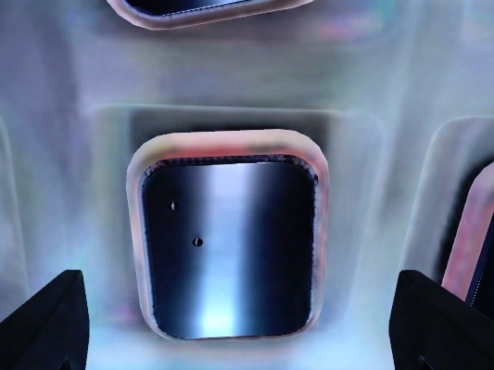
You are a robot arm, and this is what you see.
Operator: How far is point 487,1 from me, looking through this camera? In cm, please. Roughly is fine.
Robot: 10
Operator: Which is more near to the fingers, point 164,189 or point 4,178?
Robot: point 164,189
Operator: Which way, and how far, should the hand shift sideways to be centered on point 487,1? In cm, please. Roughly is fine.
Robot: right by 4
